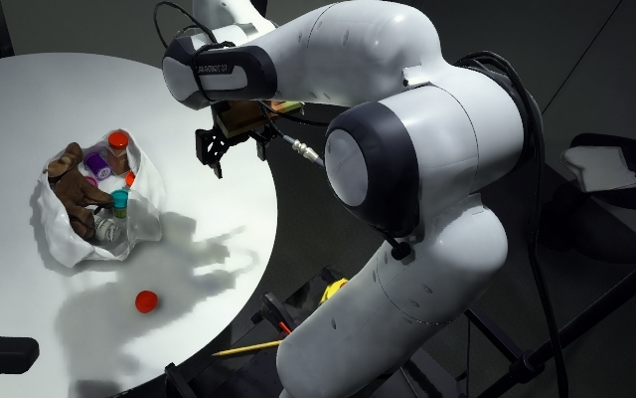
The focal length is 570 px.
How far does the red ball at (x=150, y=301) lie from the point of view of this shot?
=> about 117.3 centimeters
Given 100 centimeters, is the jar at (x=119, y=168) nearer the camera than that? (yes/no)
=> no
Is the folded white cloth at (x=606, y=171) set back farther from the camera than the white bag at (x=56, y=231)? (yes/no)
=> yes
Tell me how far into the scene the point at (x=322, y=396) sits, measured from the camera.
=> about 67.7 centimeters
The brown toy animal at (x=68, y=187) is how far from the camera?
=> about 122.9 centimeters
